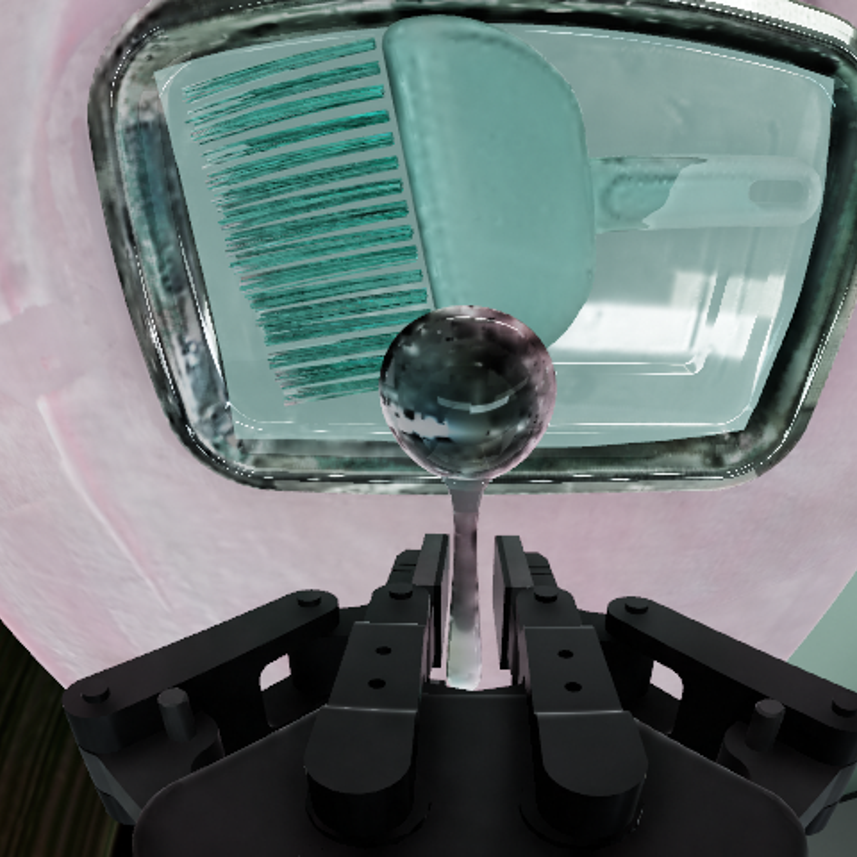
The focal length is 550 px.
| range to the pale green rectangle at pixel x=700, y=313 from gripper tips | 115 millimetres |
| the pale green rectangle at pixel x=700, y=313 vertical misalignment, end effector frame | up 75 millimetres |
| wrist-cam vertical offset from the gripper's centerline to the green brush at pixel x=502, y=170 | up 114 millimetres |
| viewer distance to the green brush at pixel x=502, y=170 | 149 millimetres |
